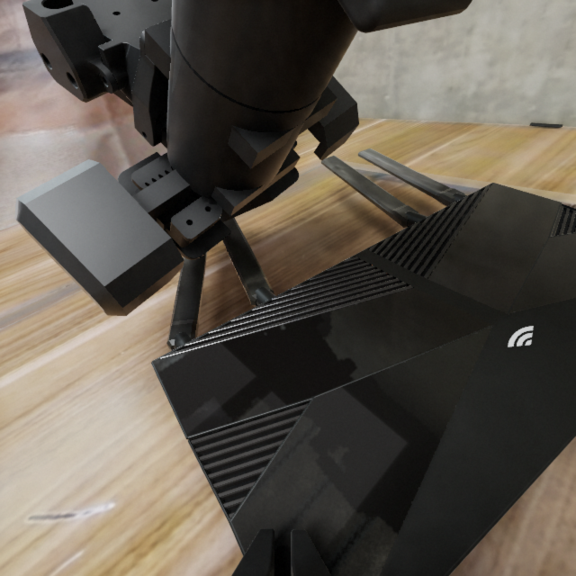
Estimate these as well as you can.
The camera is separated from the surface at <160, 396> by 193 mm.
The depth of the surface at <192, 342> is 171 mm.
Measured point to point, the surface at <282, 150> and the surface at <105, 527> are 170 mm apart.
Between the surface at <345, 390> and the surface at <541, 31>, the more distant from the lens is the surface at <541, 31>.
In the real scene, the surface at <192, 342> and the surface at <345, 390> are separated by 78 mm, point to point.
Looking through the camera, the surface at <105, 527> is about 142 mm away.
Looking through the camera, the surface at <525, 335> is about 144 mm away.
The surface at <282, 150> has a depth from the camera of 146 mm.
